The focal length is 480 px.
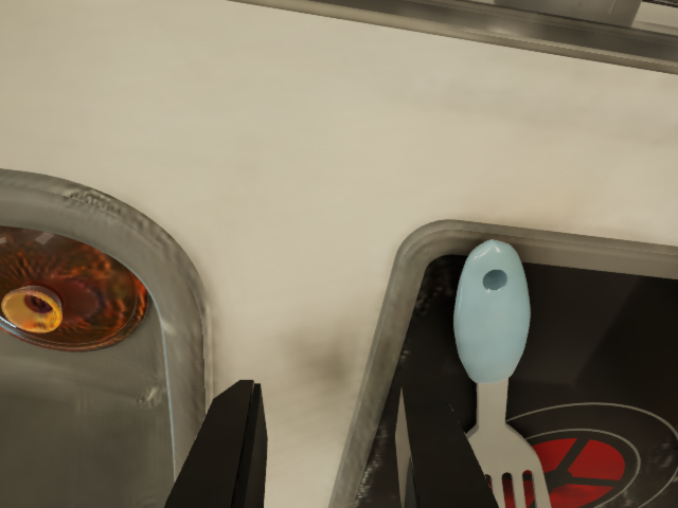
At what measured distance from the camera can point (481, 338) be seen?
12.8 cm

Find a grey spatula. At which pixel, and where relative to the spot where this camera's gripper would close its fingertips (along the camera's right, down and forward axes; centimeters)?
[485, 310], offset (3.9, -2.6, -0.1)

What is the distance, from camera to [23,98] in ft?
0.342

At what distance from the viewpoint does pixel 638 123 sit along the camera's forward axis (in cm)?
11.1

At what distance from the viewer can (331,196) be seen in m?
0.119

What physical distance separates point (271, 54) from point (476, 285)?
0.071 meters

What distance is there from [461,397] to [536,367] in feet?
0.083

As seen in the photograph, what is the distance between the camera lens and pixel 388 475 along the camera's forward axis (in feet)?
0.596

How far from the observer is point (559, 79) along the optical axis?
0.105 meters

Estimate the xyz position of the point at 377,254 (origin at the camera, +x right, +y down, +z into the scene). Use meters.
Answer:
(0.010, 0.000, 0.130)

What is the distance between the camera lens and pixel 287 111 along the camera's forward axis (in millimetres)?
107

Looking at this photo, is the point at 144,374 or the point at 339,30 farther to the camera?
the point at 144,374

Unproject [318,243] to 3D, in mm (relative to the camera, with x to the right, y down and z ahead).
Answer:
(-5, -3, 127)

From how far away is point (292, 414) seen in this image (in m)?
0.167

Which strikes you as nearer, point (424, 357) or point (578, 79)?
point (578, 79)

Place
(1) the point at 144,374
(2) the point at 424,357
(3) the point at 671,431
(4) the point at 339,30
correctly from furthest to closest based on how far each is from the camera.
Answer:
(1) the point at 144,374, (3) the point at 671,431, (2) the point at 424,357, (4) the point at 339,30

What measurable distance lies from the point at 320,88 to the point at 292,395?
0.102 meters

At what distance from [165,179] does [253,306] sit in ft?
0.145
